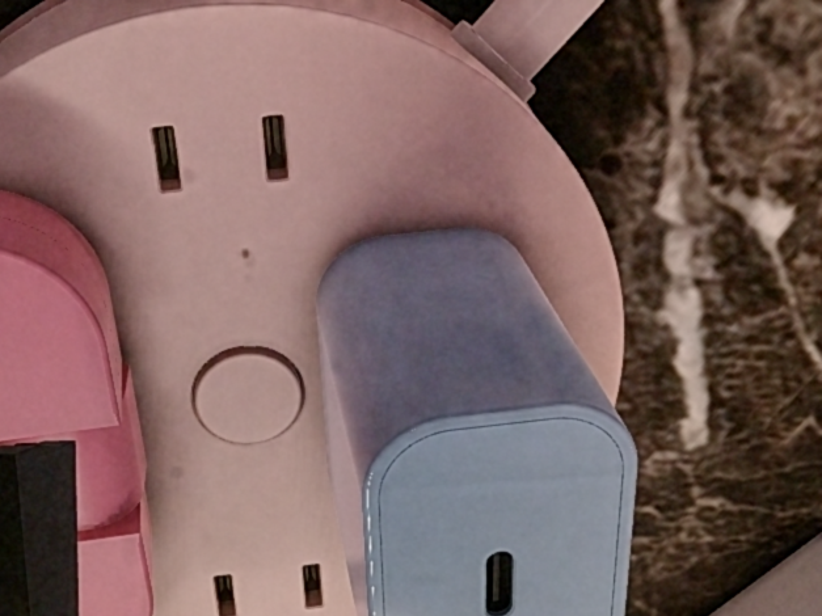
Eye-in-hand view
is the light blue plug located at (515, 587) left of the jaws No
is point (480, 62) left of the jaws No
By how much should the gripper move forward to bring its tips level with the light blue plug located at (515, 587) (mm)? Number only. 30
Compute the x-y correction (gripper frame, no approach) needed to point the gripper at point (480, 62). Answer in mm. right by 10; up by 28
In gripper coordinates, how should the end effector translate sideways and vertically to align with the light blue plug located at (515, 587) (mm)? right by 10; down by 21
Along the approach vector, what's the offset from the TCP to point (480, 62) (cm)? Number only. 7.4
